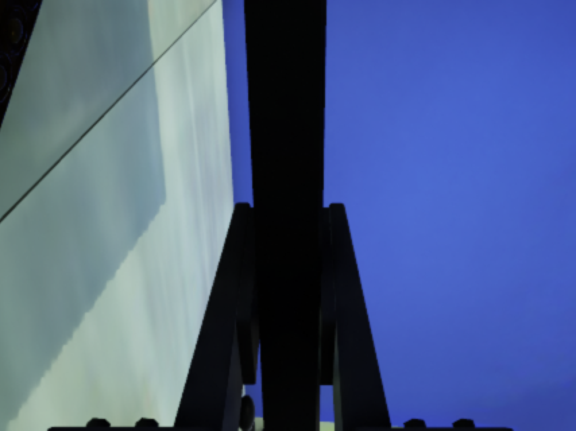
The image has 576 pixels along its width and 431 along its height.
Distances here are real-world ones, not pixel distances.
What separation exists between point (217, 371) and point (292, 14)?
0.068m

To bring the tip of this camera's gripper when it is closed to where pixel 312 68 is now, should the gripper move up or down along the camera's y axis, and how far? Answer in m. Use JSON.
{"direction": "up", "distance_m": 0.034}

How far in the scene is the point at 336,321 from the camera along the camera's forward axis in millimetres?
114

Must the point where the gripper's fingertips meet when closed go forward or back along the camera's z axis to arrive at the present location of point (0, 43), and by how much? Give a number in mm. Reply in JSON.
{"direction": "forward", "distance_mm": 35}

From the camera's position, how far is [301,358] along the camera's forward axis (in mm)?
136

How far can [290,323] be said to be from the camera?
0.430 feet

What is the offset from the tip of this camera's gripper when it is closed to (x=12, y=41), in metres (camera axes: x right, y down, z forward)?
(-0.096, -0.067, 0.040)

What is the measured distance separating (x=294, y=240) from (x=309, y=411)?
0.168 feet

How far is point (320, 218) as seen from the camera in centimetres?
11.9

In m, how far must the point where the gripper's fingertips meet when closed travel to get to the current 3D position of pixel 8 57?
0.122

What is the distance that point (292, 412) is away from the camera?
14.4cm

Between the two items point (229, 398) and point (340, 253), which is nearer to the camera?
point (229, 398)

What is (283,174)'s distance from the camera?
0.374ft

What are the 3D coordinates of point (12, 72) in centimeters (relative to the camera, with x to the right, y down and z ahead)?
(-9.7, -5.1, 19.6)

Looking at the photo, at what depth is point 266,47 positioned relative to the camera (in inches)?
4.04

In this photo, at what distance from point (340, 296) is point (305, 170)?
1.13 inches

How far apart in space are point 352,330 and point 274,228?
1.08 inches

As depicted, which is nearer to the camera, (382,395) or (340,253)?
(382,395)

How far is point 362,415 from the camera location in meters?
0.096

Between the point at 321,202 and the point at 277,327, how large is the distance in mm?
34

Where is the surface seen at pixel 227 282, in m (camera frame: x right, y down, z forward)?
(-0.014, 0.015, 0.123)

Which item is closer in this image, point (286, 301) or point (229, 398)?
point (229, 398)

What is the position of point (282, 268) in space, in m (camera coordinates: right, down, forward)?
(-0.001, 0.012, 0.124)

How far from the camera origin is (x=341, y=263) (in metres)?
0.127
